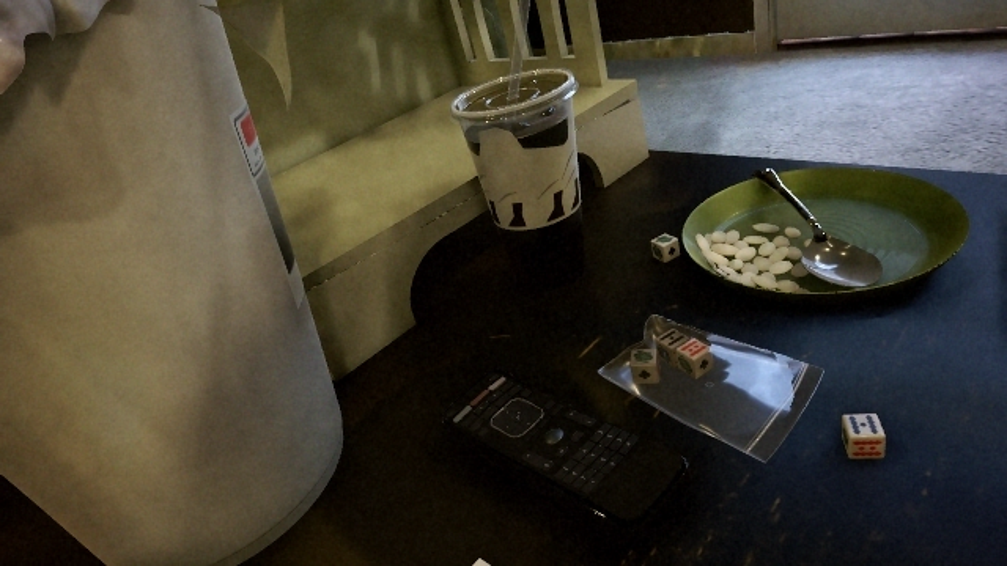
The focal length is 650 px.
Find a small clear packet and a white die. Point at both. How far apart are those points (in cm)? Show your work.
Small clear packet: pixel (746, 393), depth ≈ 35.5 cm
White die: pixel (863, 431), depth ≈ 31.1 cm
Gap in the image plane ≈ 4.1 cm
Depth gap = 35.5 - 31.1 = 4.4 cm
Straight-line distance = √(gap in the image plane² + depth gap²) = √(4.1² + 4.4²) = 6.0 cm
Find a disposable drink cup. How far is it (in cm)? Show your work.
Location: (537, 214)
Edges: (491, 212), (580, 188)
Size in the image = √((580 - 491)² + (212 - 188)²) = 92 px
True size ≈ 7.1 cm
Distance from the camera = focal length · true size / size in the image = 650 · 7.1 / 92 = 50.2 cm
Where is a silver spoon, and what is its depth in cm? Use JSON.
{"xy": [844, 255], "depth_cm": 44.3}
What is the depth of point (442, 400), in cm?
43.8
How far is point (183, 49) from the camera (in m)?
0.28
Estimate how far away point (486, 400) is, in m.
0.39
